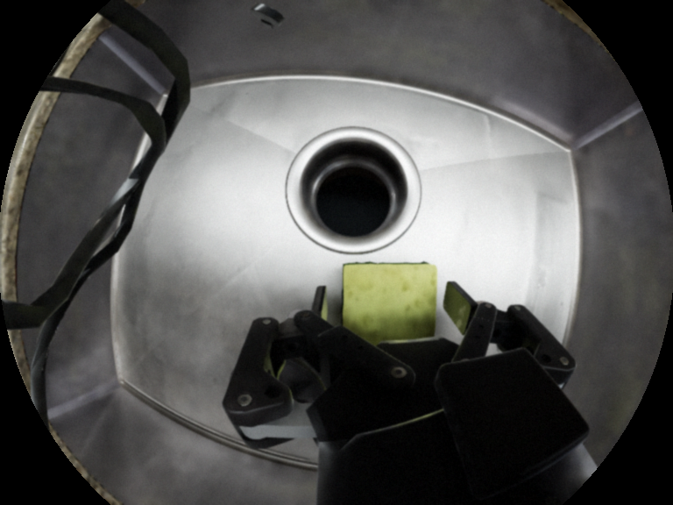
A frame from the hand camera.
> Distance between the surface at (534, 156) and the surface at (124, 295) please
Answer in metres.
0.480 m.
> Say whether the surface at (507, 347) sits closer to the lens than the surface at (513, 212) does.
Yes.
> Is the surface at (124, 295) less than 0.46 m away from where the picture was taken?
Yes.
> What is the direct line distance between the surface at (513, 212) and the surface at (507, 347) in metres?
0.133 m.
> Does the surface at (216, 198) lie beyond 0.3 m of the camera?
No.
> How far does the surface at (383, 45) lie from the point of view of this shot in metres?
0.136 m.
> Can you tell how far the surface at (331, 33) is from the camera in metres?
0.131 m.
